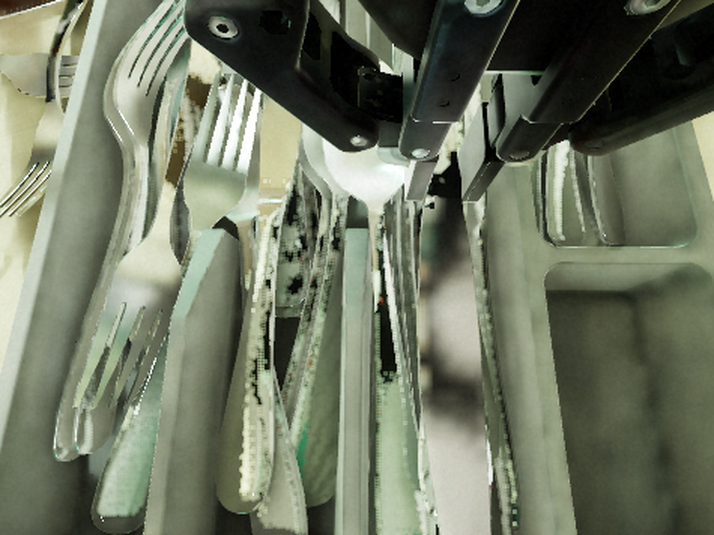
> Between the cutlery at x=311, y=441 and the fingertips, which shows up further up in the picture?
the fingertips
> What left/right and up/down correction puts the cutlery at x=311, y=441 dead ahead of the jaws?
5.1 cm left, 9.8 cm down
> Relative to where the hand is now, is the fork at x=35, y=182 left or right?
left
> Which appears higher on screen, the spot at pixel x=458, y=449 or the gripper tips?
the gripper tips
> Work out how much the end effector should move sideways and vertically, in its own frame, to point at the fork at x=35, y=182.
18.8 cm left, 1.5 cm up
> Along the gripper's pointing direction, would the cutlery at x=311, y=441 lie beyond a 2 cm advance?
yes
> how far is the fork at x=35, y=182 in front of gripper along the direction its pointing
3.0 cm
